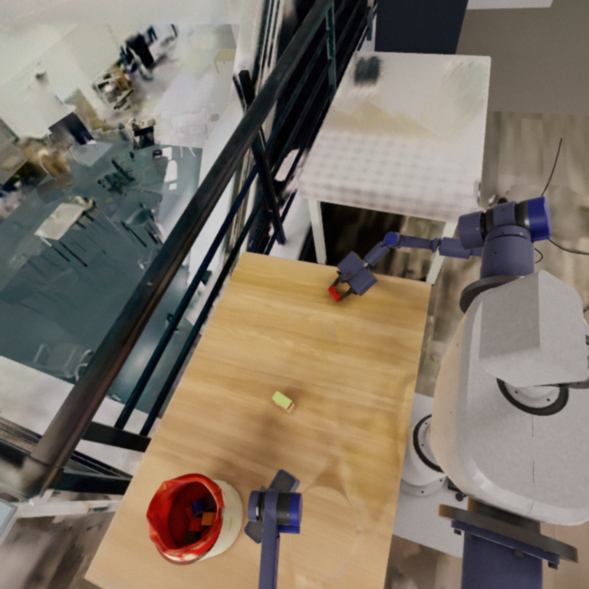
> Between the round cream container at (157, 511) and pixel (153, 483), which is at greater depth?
Pixel (153, 483) is more distant.
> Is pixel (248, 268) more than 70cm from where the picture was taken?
yes
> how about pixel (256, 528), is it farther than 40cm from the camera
yes
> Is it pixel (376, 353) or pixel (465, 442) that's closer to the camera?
I'd say pixel (465, 442).
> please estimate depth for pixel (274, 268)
It's roughly 146.8cm from the lens.
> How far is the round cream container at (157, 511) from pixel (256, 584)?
The distance is about 34.1cm.
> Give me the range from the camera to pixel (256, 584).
Pixel (256, 584) sits about 92.3cm away.
